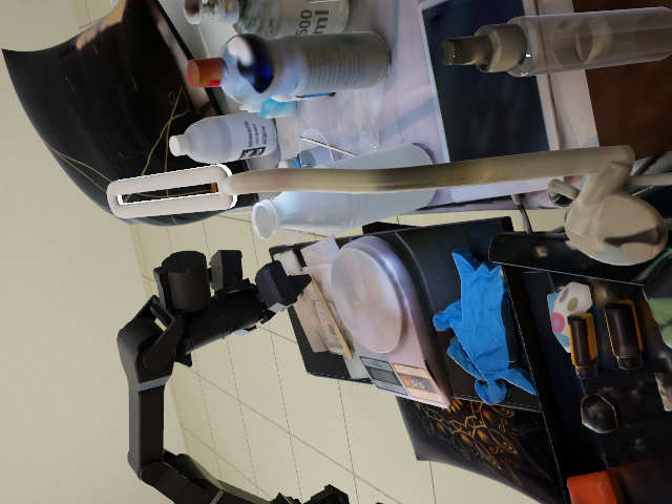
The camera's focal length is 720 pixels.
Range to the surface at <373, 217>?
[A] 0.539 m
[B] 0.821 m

[B] 0.821 m

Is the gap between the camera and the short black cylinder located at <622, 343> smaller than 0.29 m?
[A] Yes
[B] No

[B] No

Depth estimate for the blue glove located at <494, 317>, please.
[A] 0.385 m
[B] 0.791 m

[B] 0.791 m

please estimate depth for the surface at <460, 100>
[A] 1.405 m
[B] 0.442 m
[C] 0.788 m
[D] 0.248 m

[C] 0.788 m

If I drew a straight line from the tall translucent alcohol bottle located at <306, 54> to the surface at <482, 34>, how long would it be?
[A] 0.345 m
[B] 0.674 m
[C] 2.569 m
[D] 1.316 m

[A] 0.345 m

